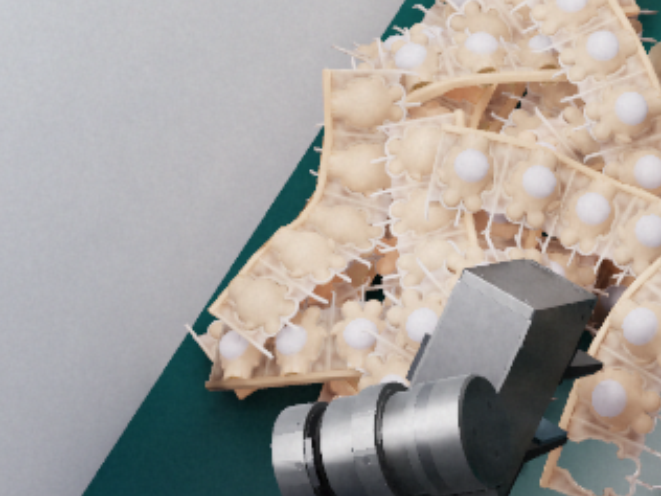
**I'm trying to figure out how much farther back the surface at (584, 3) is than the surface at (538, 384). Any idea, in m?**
0.35

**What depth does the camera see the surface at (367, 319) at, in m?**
1.85

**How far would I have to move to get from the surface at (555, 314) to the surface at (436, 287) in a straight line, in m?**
0.29

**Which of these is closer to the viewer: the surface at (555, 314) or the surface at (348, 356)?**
surface at (555, 314)

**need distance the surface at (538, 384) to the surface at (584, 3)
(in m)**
0.41

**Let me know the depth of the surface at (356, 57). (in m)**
1.95

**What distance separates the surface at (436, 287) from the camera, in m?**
1.82

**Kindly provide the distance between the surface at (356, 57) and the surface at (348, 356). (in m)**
0.21

